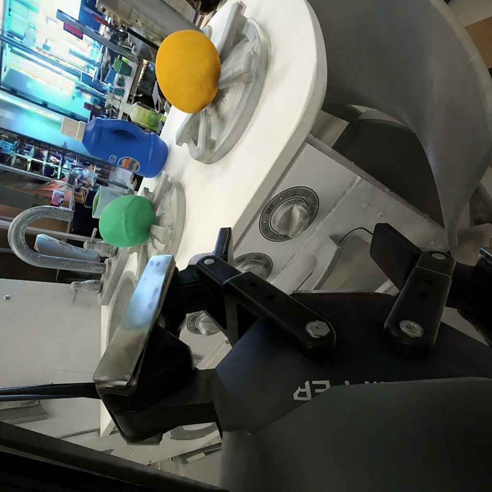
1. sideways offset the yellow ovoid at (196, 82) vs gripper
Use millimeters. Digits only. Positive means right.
-76
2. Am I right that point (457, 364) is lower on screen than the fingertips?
Yes.
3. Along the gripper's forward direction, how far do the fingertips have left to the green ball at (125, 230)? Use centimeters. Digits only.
10.4
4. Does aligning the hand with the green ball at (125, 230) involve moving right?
No.
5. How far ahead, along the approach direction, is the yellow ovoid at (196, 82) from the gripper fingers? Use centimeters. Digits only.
10.3
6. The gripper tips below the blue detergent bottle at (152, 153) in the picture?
Yes.
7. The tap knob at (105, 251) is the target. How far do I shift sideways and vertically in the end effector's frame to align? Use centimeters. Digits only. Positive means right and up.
-27.3, -14.7
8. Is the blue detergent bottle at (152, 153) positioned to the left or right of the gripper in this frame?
left
